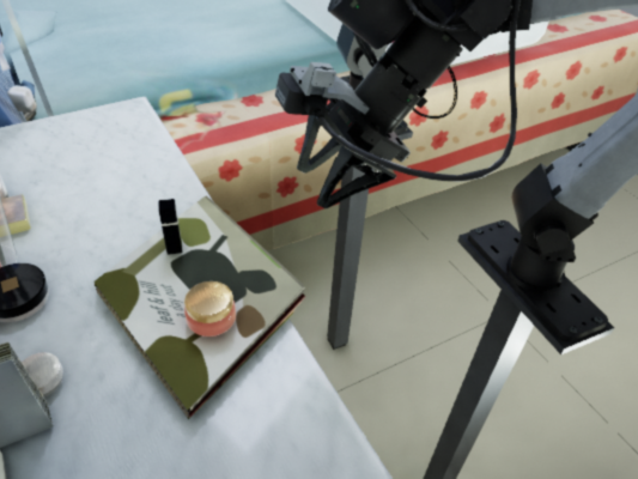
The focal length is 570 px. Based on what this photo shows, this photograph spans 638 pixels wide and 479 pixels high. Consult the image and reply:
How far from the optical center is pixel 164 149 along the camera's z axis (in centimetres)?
95.6

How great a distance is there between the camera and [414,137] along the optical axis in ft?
5.26

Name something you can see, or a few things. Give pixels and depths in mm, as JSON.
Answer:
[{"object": "round black-lidded container", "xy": [25, 282], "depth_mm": 699}, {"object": "book", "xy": [194, 362], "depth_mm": 627}]

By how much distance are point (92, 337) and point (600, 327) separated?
0.61 metres

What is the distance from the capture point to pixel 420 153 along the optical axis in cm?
165.7

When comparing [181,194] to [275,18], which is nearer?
[181,194]

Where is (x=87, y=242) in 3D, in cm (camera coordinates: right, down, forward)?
(-32.3, 0.4, 78.9)

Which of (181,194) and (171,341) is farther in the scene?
(181,194)

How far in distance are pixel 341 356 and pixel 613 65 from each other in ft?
4.21

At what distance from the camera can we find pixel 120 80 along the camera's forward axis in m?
1.43

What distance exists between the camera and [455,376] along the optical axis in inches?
59.18

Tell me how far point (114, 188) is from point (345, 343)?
84.8 centimetres

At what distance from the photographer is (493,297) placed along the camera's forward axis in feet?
5.60

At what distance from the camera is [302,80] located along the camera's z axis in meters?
0.53

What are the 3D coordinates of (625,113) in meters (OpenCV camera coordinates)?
(0.311, -0.128, 0.595)

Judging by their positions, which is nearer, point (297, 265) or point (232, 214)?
point (232, 214)

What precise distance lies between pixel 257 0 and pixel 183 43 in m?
0.37

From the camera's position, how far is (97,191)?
87.0 centimetres
